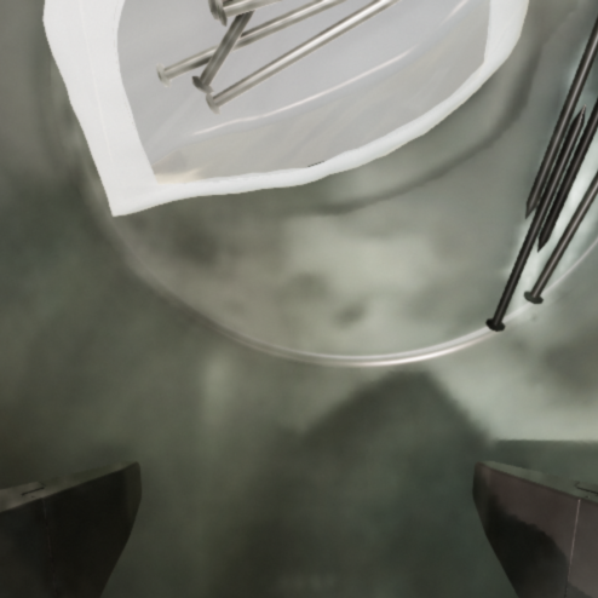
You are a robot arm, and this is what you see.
Prompt: Where does the loose nail near x=553, y=183 sit, left or right, with respect to the gripper?
Response: Confirmed: right.

Prompt: In this wrist-cam shot, should you move up or down to point straight at the loose nail near x=553, y=183?
Response: Go up.

Prompt: Which way is the surface at x=458, y=162, left or right of the gripper jaws?
Response: It's right for the surface at x=458, y=162.

Prompt: left/right + up/down from the gripper's centerline to the nail near x=310, y=46
Answer in centimeters.
Response: About 0.1 cm right and 10.5 cm up.

Prompt: In the wrist view, how should the gripper be shifted to sit in line with the surface at x=507, y=185? Answer in centimeters.
Response: Go 5.9 cm right and 7.0 cm up.

Prompt: Is it an upward or downward move in the gripper's image to point at the surface at x=458, y=162?
Response: Up in the wrist-cam view.

Prompt: How far does the hand have to reach forward to get level with the nail near x=310, y=46? Answer in centimeters.
Response: About 3.0 cm, forward only.

